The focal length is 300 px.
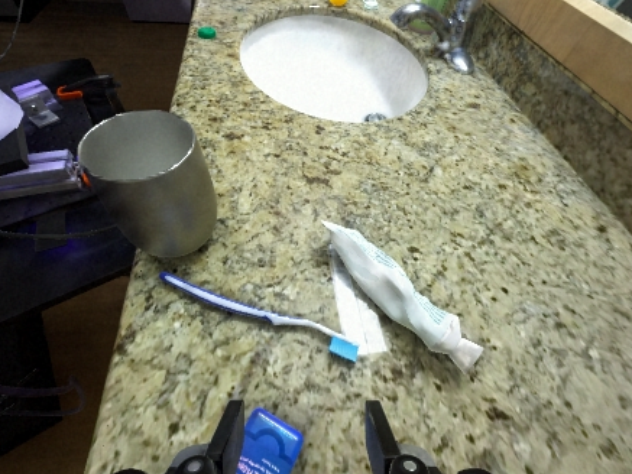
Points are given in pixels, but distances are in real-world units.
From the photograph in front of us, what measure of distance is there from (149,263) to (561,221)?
0.455 meters

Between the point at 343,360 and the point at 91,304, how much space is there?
1.159m

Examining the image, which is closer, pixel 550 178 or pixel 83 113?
pixel 550 178

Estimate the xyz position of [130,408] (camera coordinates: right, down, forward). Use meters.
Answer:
(-0.133, 0.122, 0.219)

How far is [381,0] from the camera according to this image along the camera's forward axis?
70.8 cm

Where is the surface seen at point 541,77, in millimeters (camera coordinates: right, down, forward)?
(339, -242, 447)

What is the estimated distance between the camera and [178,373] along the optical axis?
0.234 metres

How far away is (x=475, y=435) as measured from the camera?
23.2cm

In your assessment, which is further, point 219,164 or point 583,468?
point 219,164

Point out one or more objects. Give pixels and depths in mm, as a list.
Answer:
- metal tap (456, 33): 530 mm
- silver metal cup (154, 188): 202 mm
- blue toothbrush (339, 343): 246 mm
- crumpled white toothpaste tube (381, 285): 266 mm

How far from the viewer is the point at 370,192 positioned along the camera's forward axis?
35.6cm

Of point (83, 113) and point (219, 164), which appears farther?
point (83, 113)

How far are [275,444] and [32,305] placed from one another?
35.3 cm

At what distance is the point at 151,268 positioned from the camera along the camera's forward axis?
277 mm

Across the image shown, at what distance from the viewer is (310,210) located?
33.3cm

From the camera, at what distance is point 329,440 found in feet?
0.726

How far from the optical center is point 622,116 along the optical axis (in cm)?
35.2

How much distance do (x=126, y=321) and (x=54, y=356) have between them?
103.2 centimetres
